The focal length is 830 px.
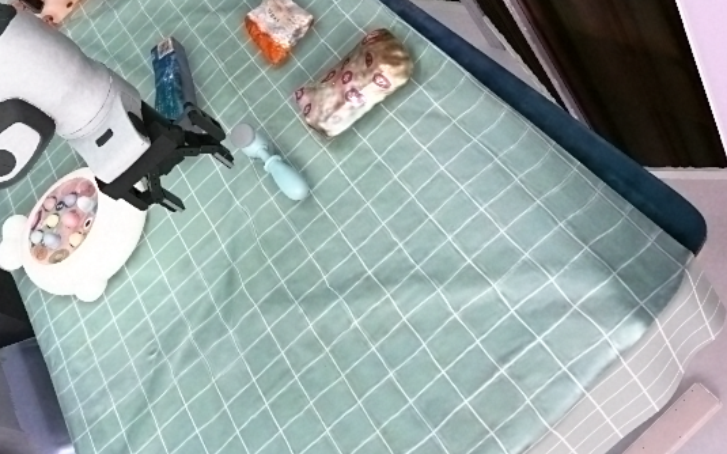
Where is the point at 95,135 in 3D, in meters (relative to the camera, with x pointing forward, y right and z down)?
(0.839, -0.274, -0.094)

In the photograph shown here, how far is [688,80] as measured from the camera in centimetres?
119.3

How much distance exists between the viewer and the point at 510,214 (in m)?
0.895

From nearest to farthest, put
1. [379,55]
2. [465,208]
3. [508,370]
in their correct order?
[508,370]
[465,208]
[379,55]

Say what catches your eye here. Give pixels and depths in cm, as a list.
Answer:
- blue toy hammer [287, 181]: 103.9 cm
- white toy [78, 253]: 116.1 cm
- brown snack bag [359, 72]: 103.8 cm

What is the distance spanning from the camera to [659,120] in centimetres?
131.9

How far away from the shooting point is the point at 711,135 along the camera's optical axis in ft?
4.323

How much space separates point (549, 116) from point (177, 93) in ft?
1.827

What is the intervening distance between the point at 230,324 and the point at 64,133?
0.321 m

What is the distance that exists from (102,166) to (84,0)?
818 millimetres

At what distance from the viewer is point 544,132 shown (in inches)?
36.41

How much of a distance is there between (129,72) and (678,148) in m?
0.920

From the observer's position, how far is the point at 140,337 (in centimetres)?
110.1

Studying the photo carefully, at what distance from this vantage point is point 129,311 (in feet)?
3.710

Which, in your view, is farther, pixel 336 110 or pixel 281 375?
pixel 336 110

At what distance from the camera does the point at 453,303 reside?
0.887 metres

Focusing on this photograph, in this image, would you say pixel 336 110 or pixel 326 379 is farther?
pixel 336 110

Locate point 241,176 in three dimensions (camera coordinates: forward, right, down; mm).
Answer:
(1128, -168, -70)
